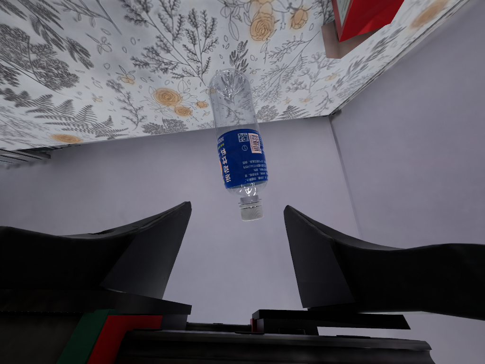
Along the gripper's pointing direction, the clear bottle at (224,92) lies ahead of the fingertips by 133 mm.
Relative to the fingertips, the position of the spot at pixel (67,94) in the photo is higher.
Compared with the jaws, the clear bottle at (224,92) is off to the left.
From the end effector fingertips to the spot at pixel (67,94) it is 268 mm.
